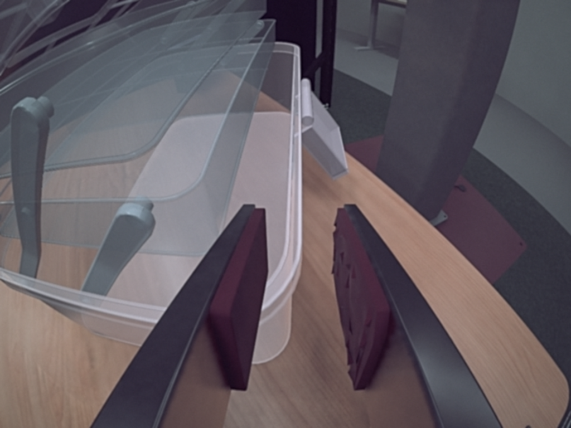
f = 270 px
The image puts the spot at pixel (291, 356) at a depth of sixteen centimetres.
As the crow flies, the spot at pixel (530, 233) to the spot at pixel (24, 309) is one hundred sixty-six centimetres.
In camera coordinates, the spot at pixel (196, 285) has a depth of four centimetres.
Between the spot at pixel (466, 97) and the spot at pixel (412, 274), the distance is thirty centimetres.
Between the spot at pixel (530, 233) and the spot at pixel (455, 161), the one that lies farther from the camera is the spot at pixel (530, 233).
In this image, the depth of the spot at pixel (24, 309) is roughly sixteen centimetres.
A string stretched from the spot at pixel (455, 161) to the spot at pixel (196, 285) would measure fifty-three centimetres.
In the depth comparison of the spot at pixel (466, 97) and the spot at pixel (412, 274), the closer one is the spot at pixel (412, 274).
